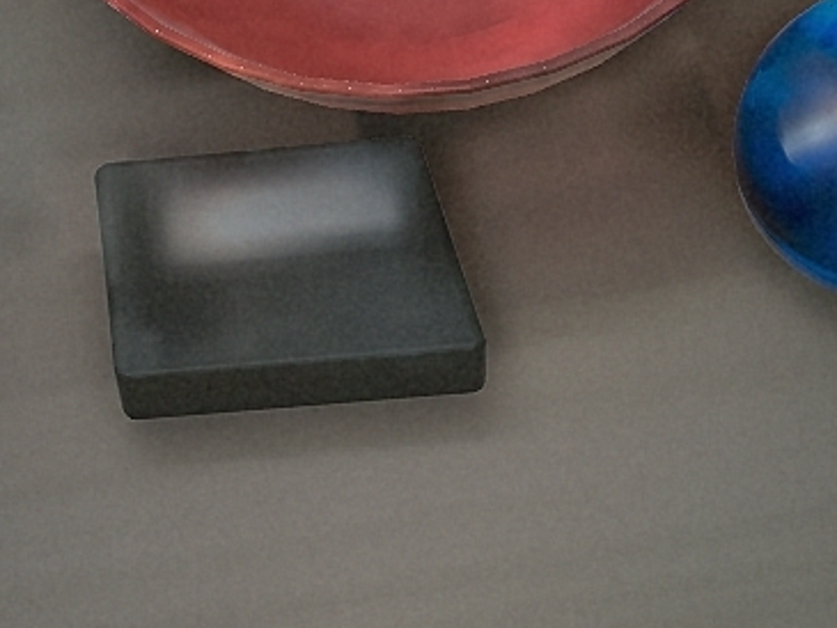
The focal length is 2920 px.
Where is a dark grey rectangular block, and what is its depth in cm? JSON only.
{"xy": [349, 271], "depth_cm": 55.9}
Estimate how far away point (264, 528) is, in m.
0.558
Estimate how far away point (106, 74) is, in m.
0.609
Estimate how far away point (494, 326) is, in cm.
57.5
